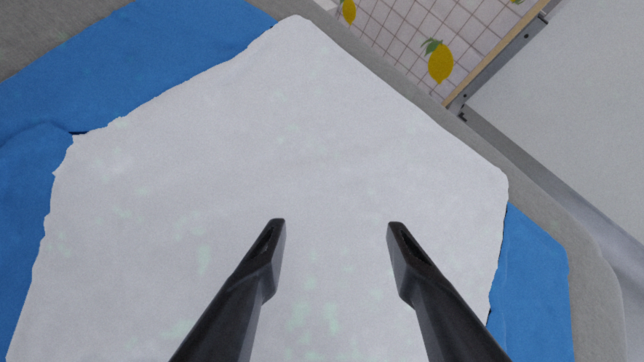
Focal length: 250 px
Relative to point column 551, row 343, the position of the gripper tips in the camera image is higher.
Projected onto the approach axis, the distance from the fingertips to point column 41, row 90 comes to 0.109 m.
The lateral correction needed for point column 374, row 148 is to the right.
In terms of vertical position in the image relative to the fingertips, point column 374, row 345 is further down.
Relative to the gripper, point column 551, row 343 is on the right.
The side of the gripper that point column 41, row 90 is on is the left.
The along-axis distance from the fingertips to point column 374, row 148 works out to 0.164 m.
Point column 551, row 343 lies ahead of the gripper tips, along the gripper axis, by 0.048 m.
